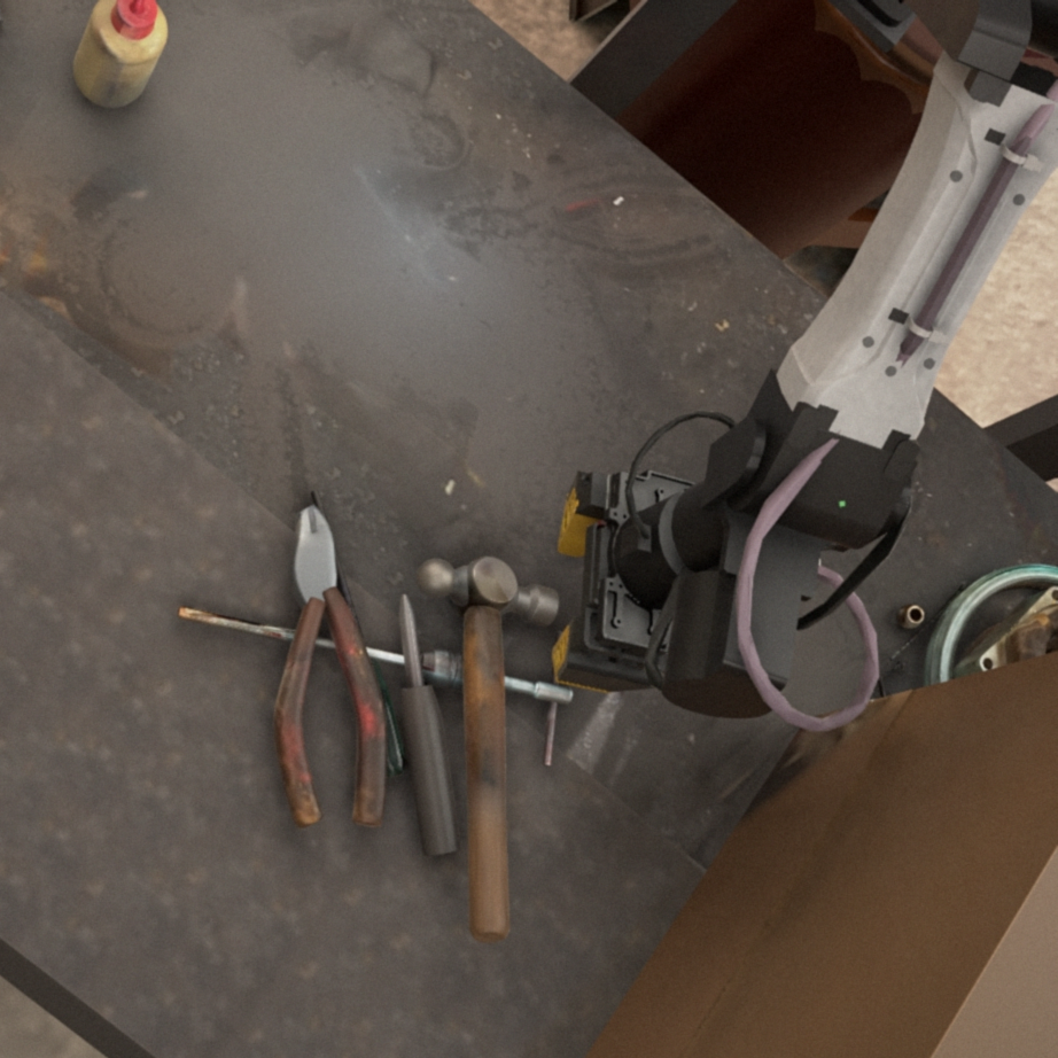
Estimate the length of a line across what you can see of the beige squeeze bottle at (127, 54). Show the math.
True span ≈ 4.2 cm
Endpoints: (82, 37), (154, 65)
Span in the image = √((154 − 82)² + (65 − 37)²) = 77 px
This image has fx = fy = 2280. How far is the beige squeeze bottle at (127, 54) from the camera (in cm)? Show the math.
Distance = focal length × true span / span in the image = 2280 × 4.2 / 77 = 124.4 cm
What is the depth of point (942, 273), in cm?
101.9
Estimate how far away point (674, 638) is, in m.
1.140
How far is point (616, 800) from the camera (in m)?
1.338
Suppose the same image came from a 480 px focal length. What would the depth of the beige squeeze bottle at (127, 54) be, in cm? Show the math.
Distance = focal length × true span / span in the image = 480 × 4.2 / 77 = 26.2 cm
